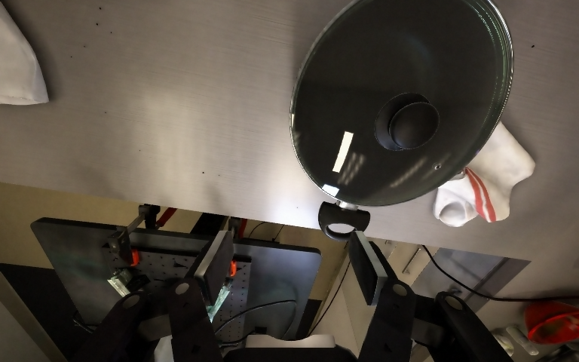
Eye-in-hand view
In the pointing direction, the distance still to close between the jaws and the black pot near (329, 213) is 0.133 meters.
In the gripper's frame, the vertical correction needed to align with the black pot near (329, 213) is 0.068 meters down.
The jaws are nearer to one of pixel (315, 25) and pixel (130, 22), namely pixel (315, 25).
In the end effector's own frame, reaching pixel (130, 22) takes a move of 0.227 meters to the left, 0.194 meters up and 0.218 meters forward.
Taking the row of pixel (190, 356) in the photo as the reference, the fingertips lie above it.
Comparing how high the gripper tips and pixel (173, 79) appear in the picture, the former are lower.
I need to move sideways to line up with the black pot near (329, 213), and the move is 0.062 meters to the right.
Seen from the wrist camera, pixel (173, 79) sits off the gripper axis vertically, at 0.123 meters up.
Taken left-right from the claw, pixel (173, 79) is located 0.186 meters to the left.
